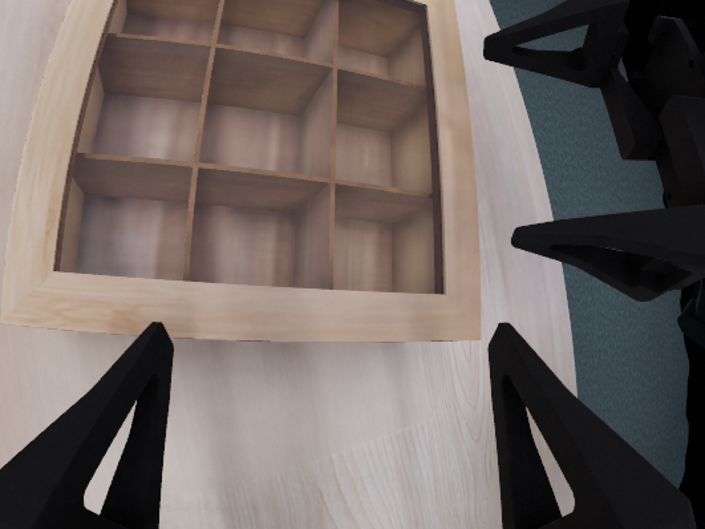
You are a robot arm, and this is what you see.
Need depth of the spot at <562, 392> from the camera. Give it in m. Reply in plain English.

From the viewpoint of this photo, the spot at <562, 392> is 0.093 m away.

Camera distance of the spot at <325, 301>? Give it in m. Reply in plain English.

The depth of the spot at <325, 301> is 0.193 m.

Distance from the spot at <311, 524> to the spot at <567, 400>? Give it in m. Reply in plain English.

Measured in 3D, the distance from the spot at <567, 400> to the spot at <311, 524> is 0.237 m.

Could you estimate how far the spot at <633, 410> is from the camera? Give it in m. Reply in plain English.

From the viewpoint of this photo, the spot at <633, 410> is 1.359 m away.

